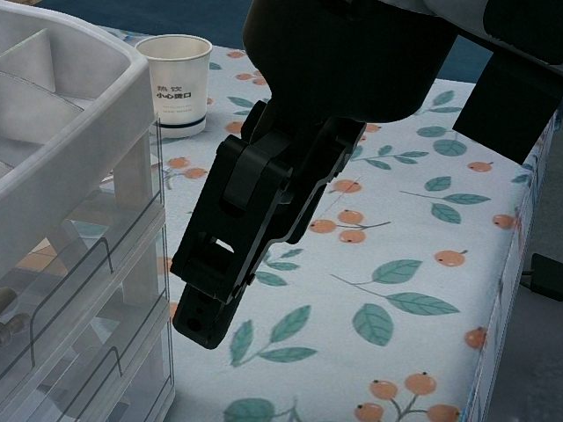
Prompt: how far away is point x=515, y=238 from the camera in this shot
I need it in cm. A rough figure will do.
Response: 70 cm

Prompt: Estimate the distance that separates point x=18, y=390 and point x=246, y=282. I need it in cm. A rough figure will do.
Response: 10 cm

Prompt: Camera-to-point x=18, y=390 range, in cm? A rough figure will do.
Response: 34 cm

